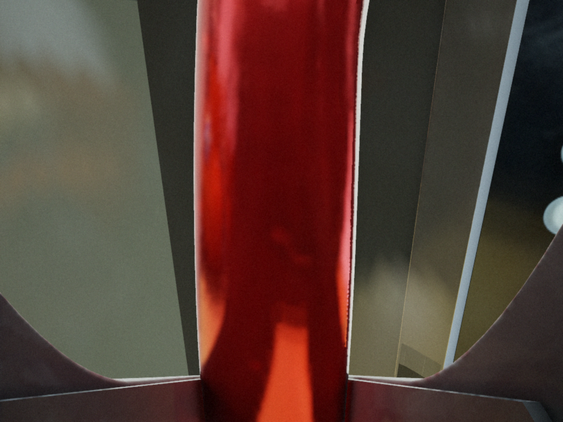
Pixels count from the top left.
- depth reading for the surface at (x=325, y=250): 7.4 centimetres.
- nearer of the surface at (x=527, y=92) and the surface at (x=106, y=403): The surface at (x=106, y=403).
- the surface at (x=539, y=167) distance from viewpoint: 10.3 centimetres.
- lens-to-surface at (x=483, y=317) distance: 12.3 centimetres.
- the surface at (x=539, y=287)/the surface at (x=355, y=181) farther from lens: The surface at (x=355, y=181).
